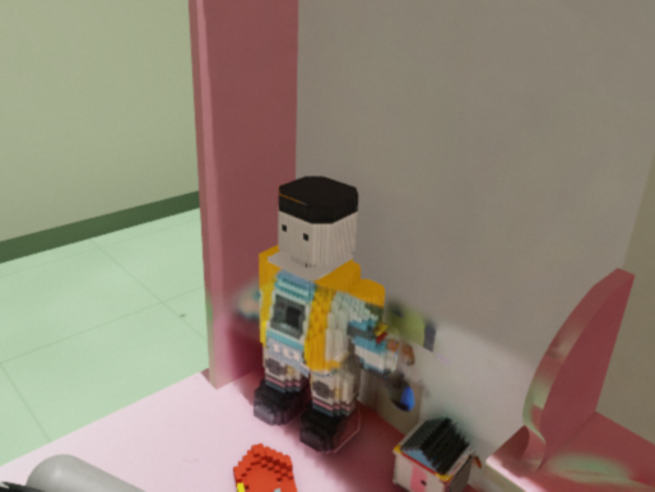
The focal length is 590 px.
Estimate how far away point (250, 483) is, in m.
0.73
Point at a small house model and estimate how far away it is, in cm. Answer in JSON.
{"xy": [445, 468], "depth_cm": 69.5}
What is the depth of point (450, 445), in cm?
71.9
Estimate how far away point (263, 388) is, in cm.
84.8
